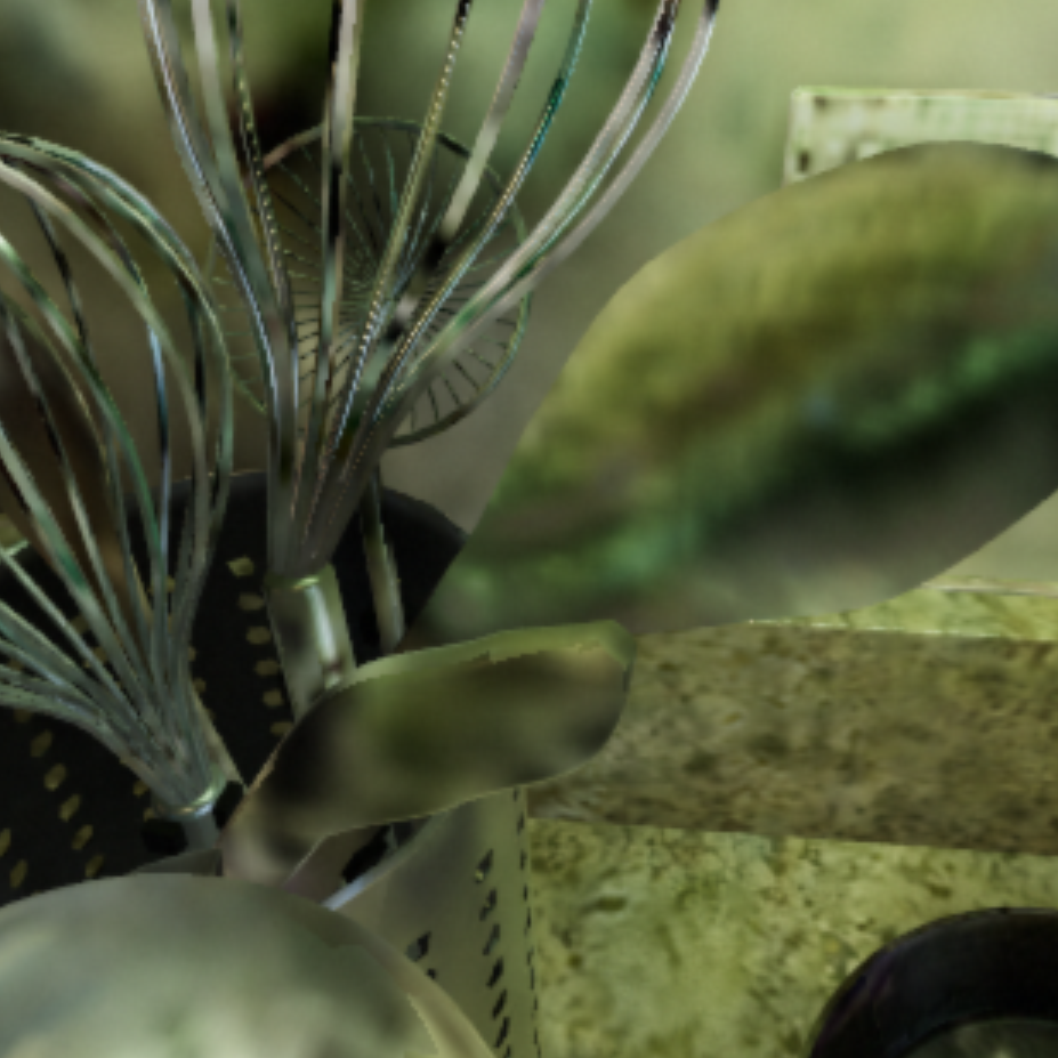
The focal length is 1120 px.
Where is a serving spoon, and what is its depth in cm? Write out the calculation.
Position in the image: (857, 368)
Edges: (697, 229), (825, 612)
Span in pixels = √((825 - 697)² + (612 - 229)²) = 404 px
True span ≈ 5.4 cm
Depth = focal length · true span / span in pixels = 1120 · 5.4 / 404 = 15.0 cm
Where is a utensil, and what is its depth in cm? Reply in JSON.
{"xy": [330, 768], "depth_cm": 16.2}
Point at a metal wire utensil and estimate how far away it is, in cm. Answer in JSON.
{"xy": [320, 511], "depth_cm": 21.3}
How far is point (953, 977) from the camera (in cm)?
32.4
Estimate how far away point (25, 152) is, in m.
0.141
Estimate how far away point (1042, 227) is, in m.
0.130
